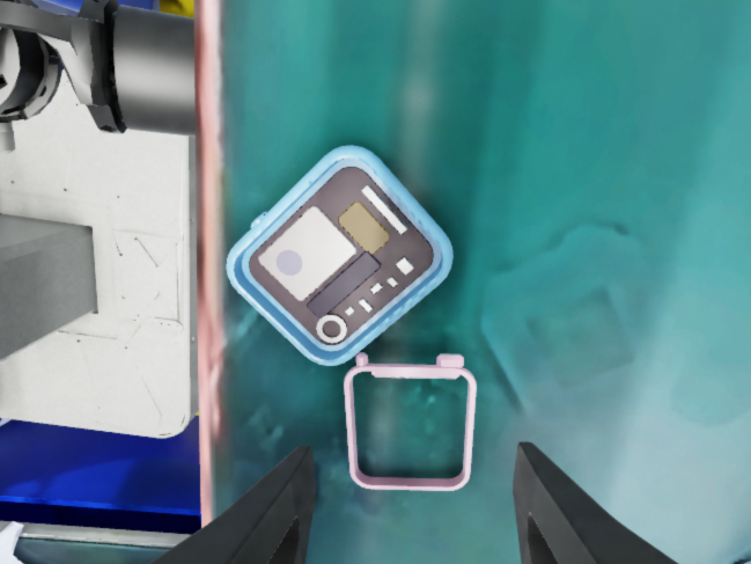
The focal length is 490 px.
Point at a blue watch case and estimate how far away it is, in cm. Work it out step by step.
Location: (316, 283)
Endpoints: (269, 322), (410, 194)
Size in the image = √((410 − 269)² + (322 − 194)²) = 190 px
True size ≈ 4.6 cm
Distance from the camera = focal length × true size ÷ size in the image = 490 × 4.6 ÷ 190 = 11.9 cm
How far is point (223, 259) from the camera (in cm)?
12.4
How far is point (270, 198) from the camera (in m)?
0.119
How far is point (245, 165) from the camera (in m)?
0.116
